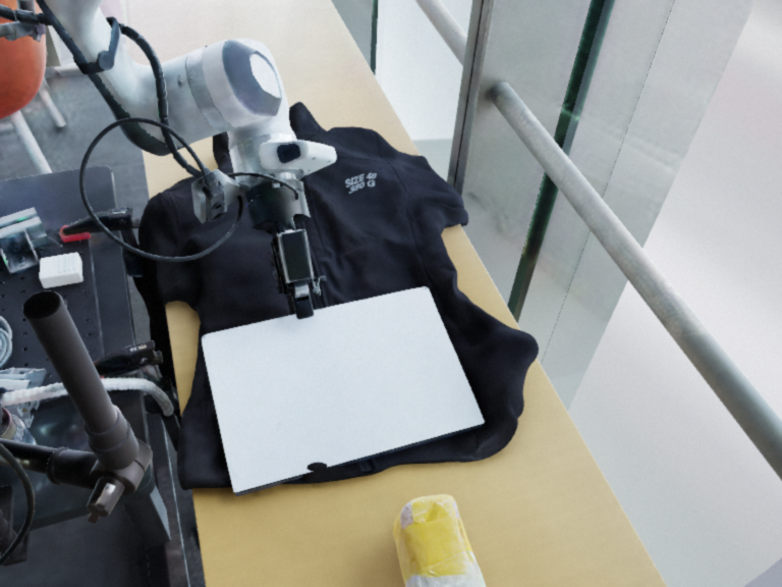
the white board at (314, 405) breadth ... 203 millimeters.
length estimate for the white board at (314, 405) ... 299 millimeters.
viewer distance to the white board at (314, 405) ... 804 millimeters.
